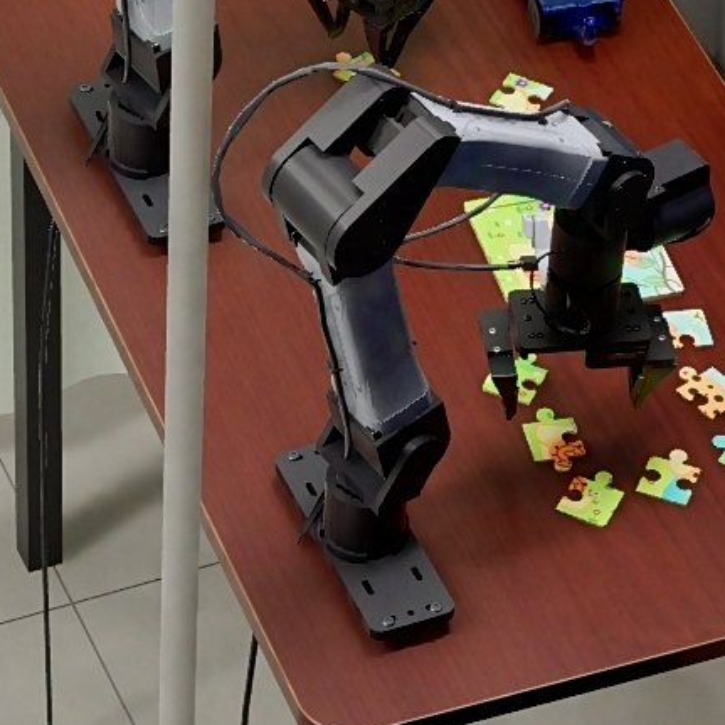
**Question:** Need the farther of the point at (164, 643) and the point at (719, 377) from the camera. Use a full sentence.
**Answer:** In terms of distance to the camera, between the point at (164, 643) and the point at (719, 377) the larger belongs to the point at (719, 377).

**Question:** Along the viewing direction, how far away is the point at (352, 367)? No need to be exact. Use a full sentence.
**Answer:** The point at (352, 367) is at a depth of 318 cm.

**Question:** Give me the depth of the point at (375, 603). No need to be exact. Use a full sentence.
**Answer:** The distance from the camera to the point at (375, 603) is 329 cm.

**Question:** What depth would a depth sensor at the camera report for the point at (433, 680)? No need to be exact. Use a full sentence.
**Answer:** The range from the camera to the point at (433, 680) is 327 cm.

